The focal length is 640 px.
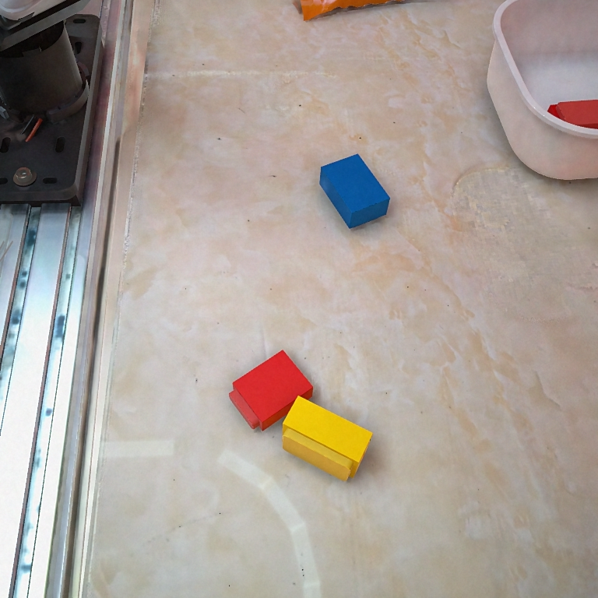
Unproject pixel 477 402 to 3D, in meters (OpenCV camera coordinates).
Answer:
(0.114, 0.066, 0.409)

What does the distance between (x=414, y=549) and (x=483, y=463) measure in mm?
68

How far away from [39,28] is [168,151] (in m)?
0.13

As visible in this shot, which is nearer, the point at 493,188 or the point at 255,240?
the point at 255,240

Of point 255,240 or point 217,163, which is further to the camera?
point 217,163

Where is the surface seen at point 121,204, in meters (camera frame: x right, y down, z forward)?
(-0.138, -0.073, 0.498)

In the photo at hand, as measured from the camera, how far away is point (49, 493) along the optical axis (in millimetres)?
371

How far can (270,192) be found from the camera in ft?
1.61

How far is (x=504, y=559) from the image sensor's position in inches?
14.18

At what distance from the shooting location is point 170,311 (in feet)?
1.43

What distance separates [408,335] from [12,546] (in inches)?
10.63

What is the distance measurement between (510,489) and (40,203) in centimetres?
38.2

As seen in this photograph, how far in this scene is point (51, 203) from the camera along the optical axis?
48.0 cm

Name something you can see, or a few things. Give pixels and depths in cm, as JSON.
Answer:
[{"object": "blue toy brick", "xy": [359, 195], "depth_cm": 46.2}, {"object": "small red toy brick", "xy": [276, 381], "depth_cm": 39.4}, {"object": "yellow toy brick", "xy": [319, 430], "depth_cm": 36.2}]

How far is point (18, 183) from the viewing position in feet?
1.49

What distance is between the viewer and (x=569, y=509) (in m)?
0.38

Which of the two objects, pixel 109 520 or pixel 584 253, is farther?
pixel 584 253

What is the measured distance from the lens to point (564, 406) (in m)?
0.41
